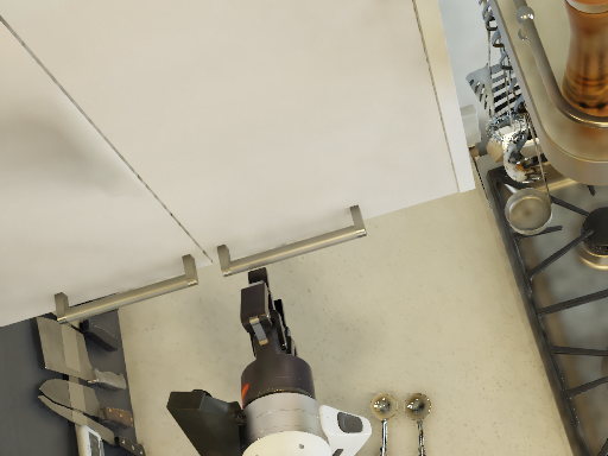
Question: closer one? the carving knife @ [106, 432] / the spot at [223, 251]
(A) the carving knife @ [106, 432] (B) the spot at [223, 251]
Answer: (B)

Question: State how much farther from the camera the spot at [533, 236] is than the silver ladle @ [531, 217].
(A) 0.1 m (B) 0.2 m (C) 0.4 m (D) 0.8 m
Answer: (C)

Question: Could you work out the distance between the cleaver @ [73, 353] and the silver ladle @ [531, 217]?
(A) 0.7 m (B) 1.1 m
Answer: (A)

Question: Estimate the distance between the camera and the cleaver @ [73, 353].
(A) 1.6 m (B) 7.1 m (C) 3.3 m (D) 15.3 m
Answer: (A)

Question: What distance separates the spot at [21, 30] from the camera?
(A) 1.4 m (B) 0.8 m
Answer: (B)

Question: The spot at [99, 377] is how far from the camera?
(A) 0.4 m (B) 1.6 m (C) 0.8 m
Answer: (B)

